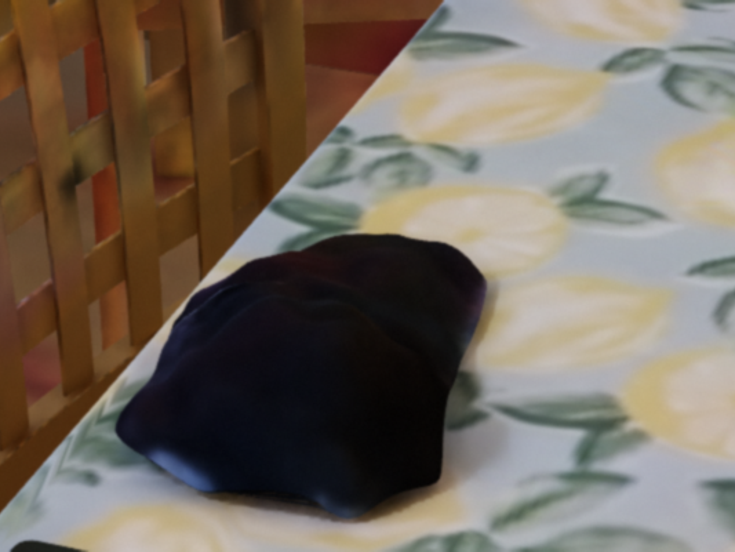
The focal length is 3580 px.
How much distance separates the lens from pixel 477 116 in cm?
139.7

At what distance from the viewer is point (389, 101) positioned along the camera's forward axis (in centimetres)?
140.9

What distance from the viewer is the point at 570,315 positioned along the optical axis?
1257 millimetres

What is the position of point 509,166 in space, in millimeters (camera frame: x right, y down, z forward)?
(54, -42, 1359)

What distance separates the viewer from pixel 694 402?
1.203 m

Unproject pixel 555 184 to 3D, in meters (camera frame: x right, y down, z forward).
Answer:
(0.071, -0.035, 1.346)

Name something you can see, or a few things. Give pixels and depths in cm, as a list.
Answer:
- black cloth (287, 338): 115.0 cm

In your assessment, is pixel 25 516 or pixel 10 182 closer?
pixel 25 516

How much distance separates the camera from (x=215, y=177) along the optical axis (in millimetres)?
1737

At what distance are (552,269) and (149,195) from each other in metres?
0.449

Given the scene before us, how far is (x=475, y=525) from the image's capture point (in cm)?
113.9

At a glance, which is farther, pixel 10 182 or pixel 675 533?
pixel 10 182

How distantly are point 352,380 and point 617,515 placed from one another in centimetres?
9.5

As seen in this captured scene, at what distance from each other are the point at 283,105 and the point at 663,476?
0.626 metres

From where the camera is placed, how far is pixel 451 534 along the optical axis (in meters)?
1.135

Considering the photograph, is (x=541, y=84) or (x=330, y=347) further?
(x=541, y=84)

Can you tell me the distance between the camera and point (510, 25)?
1.471 m

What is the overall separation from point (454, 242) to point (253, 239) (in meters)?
0.074
